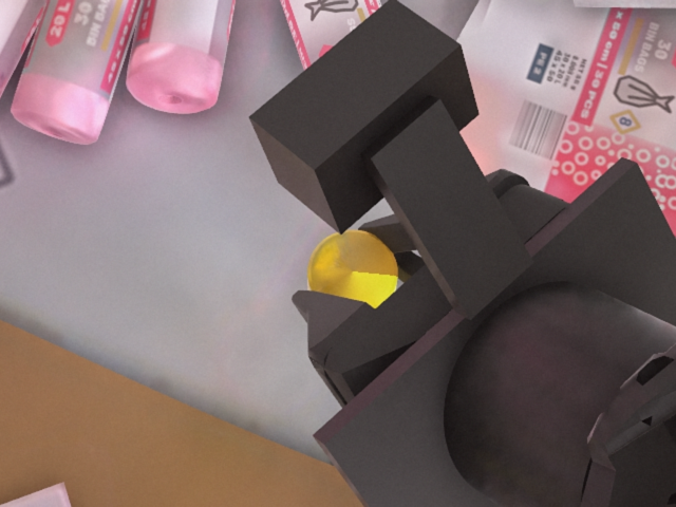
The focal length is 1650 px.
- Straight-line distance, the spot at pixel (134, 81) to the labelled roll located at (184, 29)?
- 2.3 cm
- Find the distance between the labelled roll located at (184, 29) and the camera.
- 51.3 cm
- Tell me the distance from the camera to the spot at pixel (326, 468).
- 49.2 cm
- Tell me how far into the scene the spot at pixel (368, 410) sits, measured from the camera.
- 37.8 cm
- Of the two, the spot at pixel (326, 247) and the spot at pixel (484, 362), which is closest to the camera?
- The spot at pixel (484, 362)
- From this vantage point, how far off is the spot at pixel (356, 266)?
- 47.0 cm
